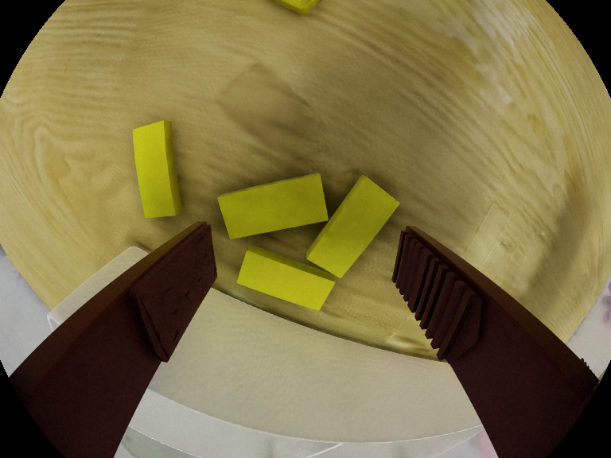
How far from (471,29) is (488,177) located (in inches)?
3.42

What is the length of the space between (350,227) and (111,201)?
13.4cm

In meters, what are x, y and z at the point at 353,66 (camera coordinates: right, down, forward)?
(0.021, -0.071, 0.081)

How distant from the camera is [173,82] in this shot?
0.264ft

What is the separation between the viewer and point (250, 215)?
0.096m

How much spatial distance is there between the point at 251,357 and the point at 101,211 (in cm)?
12.4

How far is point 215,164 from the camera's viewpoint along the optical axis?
0.096 meters

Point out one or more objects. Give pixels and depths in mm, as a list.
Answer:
- yellow domino (297, 275): 107 mm

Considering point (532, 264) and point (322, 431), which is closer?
point (322, 431)

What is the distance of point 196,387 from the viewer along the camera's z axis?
0.063m

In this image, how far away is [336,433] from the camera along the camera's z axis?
0.223 feet

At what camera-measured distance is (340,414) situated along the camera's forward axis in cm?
7.8

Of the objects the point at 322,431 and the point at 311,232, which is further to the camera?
the point at 311,232

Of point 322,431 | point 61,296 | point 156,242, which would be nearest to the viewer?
point 322,431

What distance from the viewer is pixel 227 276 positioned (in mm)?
116

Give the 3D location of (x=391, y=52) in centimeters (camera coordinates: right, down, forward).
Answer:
(3.9, -8.0, 7.7)

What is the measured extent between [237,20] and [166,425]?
25.5cm

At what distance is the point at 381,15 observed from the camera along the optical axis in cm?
7.0
